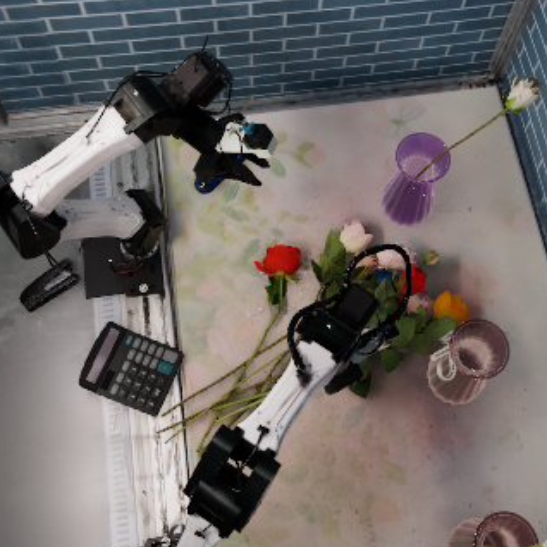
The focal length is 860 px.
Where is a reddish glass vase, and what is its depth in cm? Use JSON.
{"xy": [461, 370], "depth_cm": 134.9}
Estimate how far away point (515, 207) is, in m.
1.72
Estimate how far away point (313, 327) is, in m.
1.22
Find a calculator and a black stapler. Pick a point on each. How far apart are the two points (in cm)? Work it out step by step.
Calculator: at (131, 381), depth ~ 147.7 cm
Black stapler: at (36, 288), depth ~ 152.6 cm
Gap across the image ~ 23.7 cm
Depth gap = 152.6 - 147.7 = 4.9 cm
Distance = sqrt(gap across the image**2 + depth gap**2) = sqrt(23.7**2 + 4.9**2) = 24.2 cm
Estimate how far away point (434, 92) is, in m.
1.84
